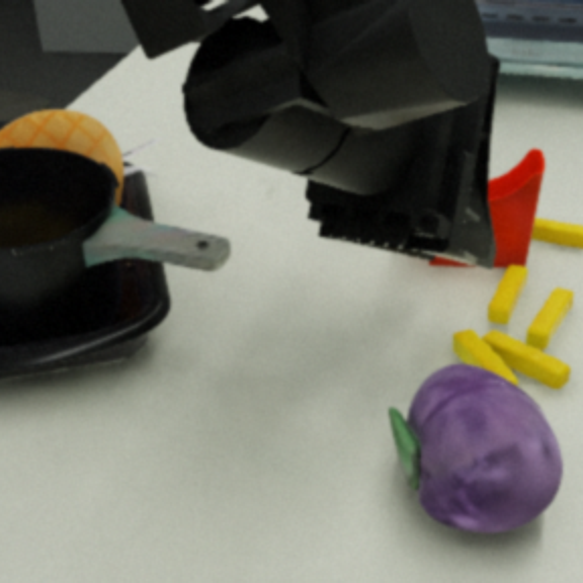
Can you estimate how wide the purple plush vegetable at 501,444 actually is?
6.4 centimeters.
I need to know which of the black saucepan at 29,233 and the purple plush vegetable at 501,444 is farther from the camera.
The black saucepan.
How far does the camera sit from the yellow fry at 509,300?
59.8 centimeters.
